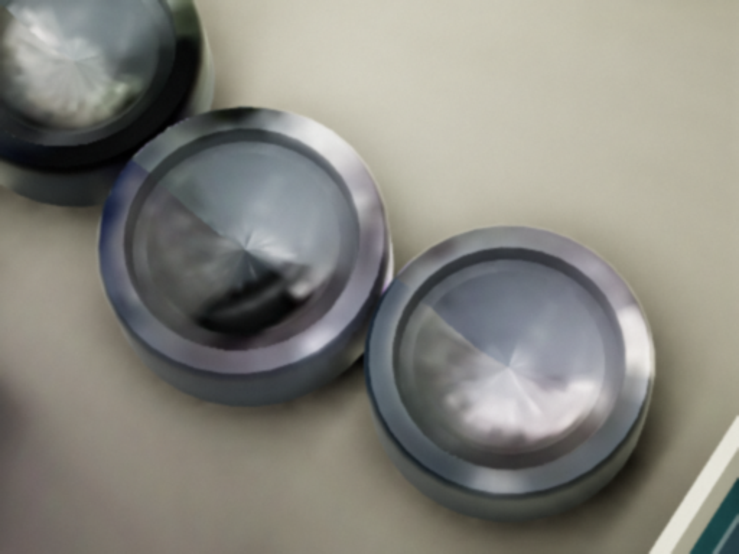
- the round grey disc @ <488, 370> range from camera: 40.9 cm
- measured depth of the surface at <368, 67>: 44.8 cm
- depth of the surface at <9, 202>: 44.1 cm
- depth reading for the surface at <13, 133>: 42.7 cm
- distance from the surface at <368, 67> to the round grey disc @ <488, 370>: 7.7 cm
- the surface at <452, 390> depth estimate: 40.7 cm
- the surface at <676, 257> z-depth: 43.0 cm
